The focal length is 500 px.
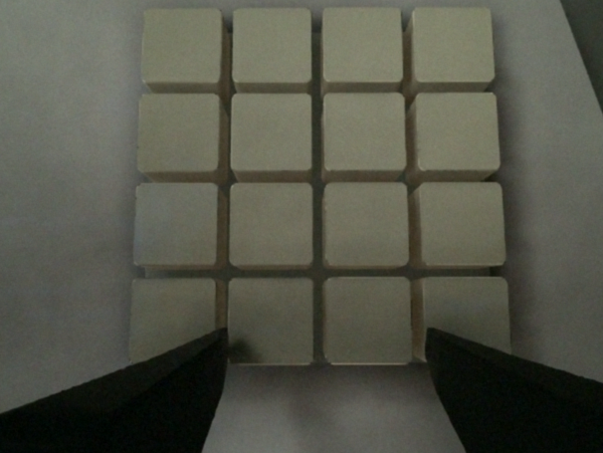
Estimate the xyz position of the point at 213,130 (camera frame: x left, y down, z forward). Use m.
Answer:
(0.030, -0.033, 0.171)

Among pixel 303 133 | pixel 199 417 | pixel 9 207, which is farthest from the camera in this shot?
pixel 9 207

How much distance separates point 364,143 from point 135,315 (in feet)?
0.313

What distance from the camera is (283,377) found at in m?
0.182

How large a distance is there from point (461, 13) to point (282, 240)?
10.3 centimetres

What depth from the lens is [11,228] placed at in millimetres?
190

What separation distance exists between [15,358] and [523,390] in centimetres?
17.3

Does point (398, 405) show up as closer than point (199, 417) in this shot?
No

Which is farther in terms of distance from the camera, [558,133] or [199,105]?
[558,133]

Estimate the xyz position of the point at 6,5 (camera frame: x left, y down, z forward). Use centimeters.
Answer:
(12.1, -9.1, 20.3)

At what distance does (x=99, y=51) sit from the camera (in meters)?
0.200

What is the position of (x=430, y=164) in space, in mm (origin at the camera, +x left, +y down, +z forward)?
(-44, -21, 169)

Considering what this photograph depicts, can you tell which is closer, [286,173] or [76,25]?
[286,173]

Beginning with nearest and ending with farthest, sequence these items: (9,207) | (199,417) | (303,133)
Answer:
(199,417)
(303,133)
(9,207)

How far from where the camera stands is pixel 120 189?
0.630 feet

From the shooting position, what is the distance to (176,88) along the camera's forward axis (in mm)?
178

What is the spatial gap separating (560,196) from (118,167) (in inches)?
6.77

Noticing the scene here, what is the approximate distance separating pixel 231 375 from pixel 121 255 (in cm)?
6.2

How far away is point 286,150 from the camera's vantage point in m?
0.170

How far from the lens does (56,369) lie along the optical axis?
182 millimetres

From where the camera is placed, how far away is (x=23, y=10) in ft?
0.665

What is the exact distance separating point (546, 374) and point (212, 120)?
0.126 m

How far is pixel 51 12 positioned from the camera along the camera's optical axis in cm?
20.3
